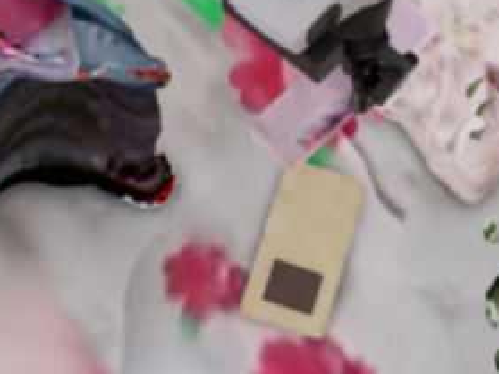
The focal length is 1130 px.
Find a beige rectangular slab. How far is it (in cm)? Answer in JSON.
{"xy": [304, 204], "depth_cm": 101.8}
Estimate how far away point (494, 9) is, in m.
1.063
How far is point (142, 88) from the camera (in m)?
0.841
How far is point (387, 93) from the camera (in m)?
0.862
